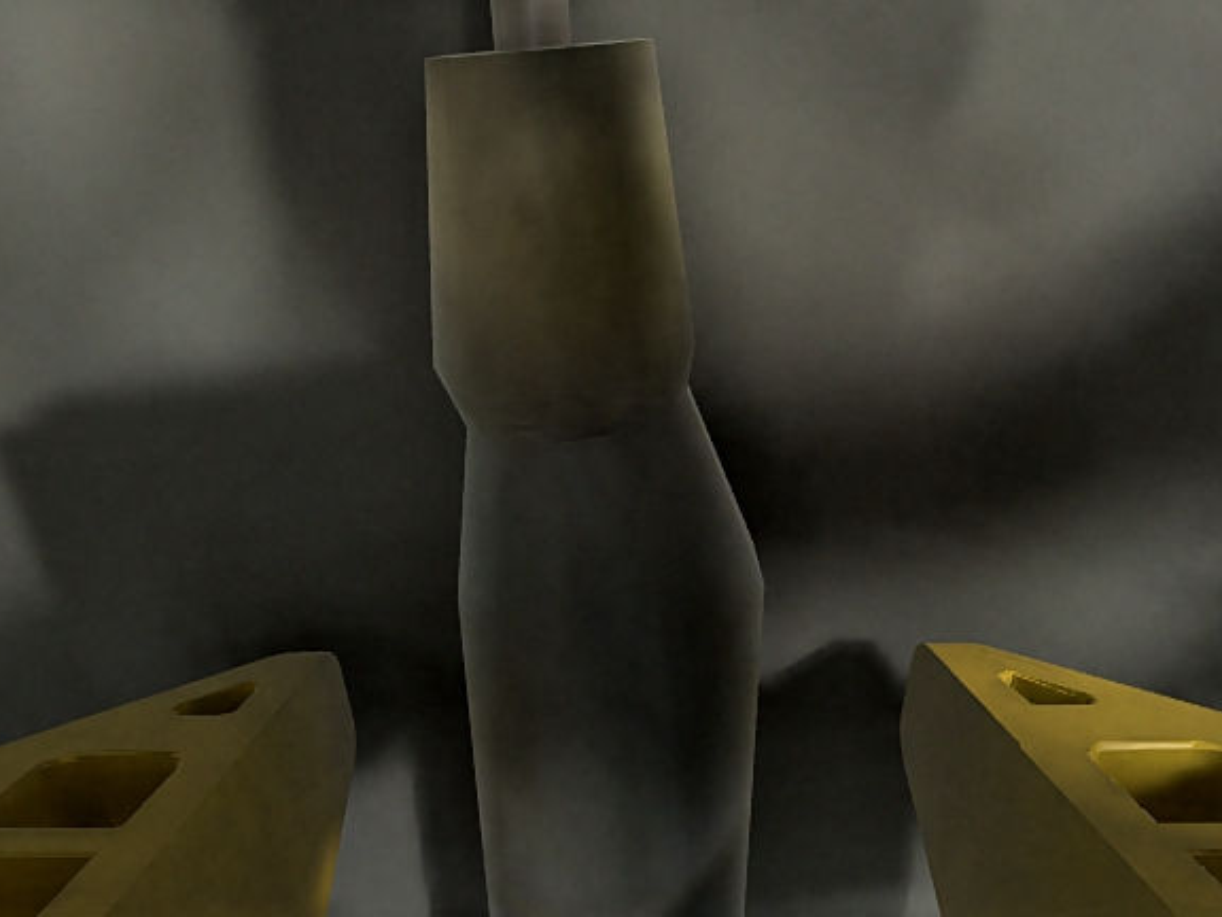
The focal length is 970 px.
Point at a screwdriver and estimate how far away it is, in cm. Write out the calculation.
Position in the image: (575, 803)
Edge pixels: (465, 473), (714, 448)
Size in the image = sqrt((714 - 465)^2 + (473 - 448)^2) = 250 px
Real size: about 1.9 cm
Distance = focal length * real size / size in the image = 970 * 1.9 / 250 = 7.4 cm
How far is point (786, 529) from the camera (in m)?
0.09
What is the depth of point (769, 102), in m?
0.07
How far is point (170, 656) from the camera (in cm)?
10.5
